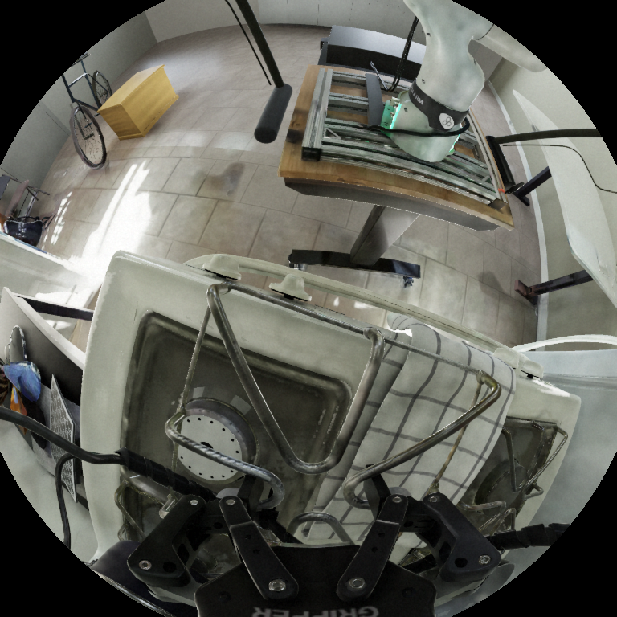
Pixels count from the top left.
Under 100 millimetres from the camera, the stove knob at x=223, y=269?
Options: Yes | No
No
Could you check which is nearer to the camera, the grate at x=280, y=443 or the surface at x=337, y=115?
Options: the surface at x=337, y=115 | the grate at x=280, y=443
the grate at x=280, y=443
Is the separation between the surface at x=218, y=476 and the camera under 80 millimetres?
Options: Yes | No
No
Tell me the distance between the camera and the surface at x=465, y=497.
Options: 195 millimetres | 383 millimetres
195 millimetres
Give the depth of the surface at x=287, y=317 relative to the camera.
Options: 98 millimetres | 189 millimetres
189 millimetres
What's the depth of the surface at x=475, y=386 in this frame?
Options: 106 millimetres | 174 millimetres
174 millimetres
